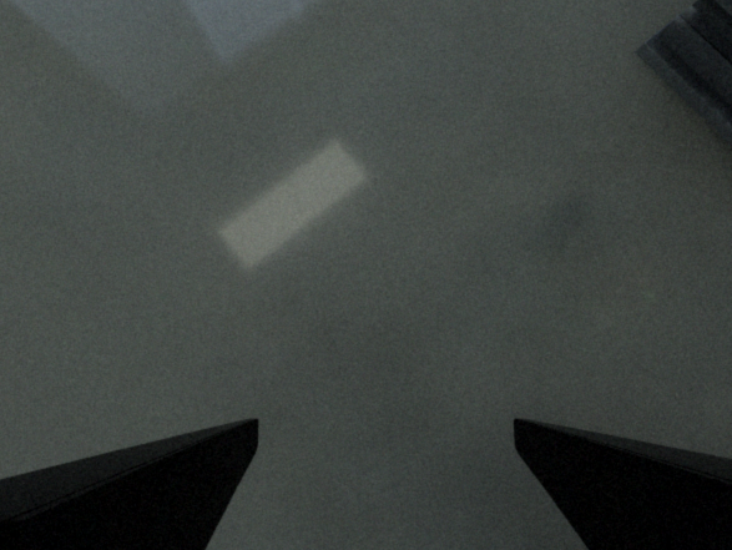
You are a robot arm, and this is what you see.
From where the picture was taken, the point at (534,216) is about 19.3 centimeters away.
Looking through the camera, the point at (191,48) is about 20.4 centimeters away.
The z-distance from the camera to the point at (571,306) is 18.7 centimeters.
